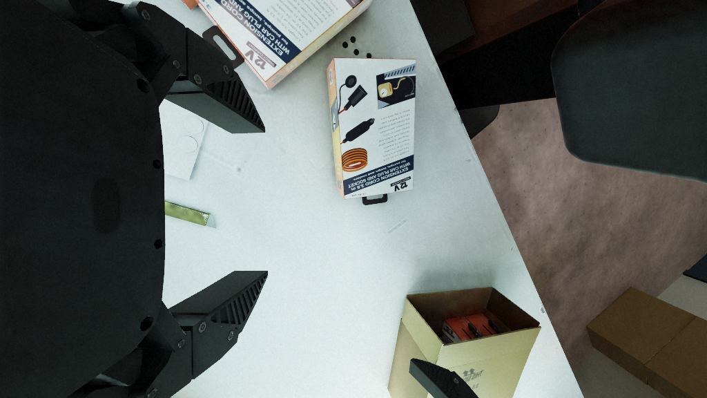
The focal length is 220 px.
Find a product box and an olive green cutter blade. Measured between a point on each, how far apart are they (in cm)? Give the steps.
Product box: at (373, 111), depth ≈ 26.8 cm
Olive green cutter blade: at (204, 220), depth ≈ 29.4 cm
Gap across the image ≈ 26.0 cm
Depth gap = 29.4 - 26.8 = 2.6 cm
Total distance = √(gap across the image² + depth gap²) = √(26.0² + 2.6²) = 26.1 cm
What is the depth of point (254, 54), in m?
0.221
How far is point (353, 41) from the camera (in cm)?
28.6
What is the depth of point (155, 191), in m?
0.067
